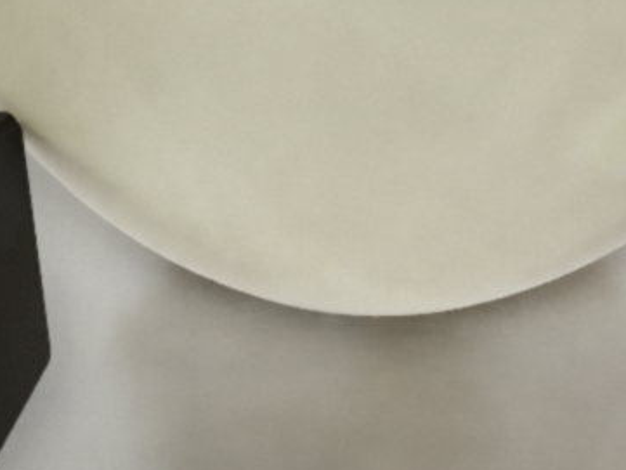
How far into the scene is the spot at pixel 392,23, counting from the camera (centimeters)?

approximately 4.1 centimeters

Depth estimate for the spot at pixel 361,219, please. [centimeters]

approximately 6.4 centimeters

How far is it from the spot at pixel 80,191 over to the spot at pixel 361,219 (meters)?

approximately 0.028 meters

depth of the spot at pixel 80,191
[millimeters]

approximately 79 millimeters

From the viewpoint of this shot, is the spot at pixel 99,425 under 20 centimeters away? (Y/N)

Y

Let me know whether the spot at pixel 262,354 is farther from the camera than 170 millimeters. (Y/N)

N

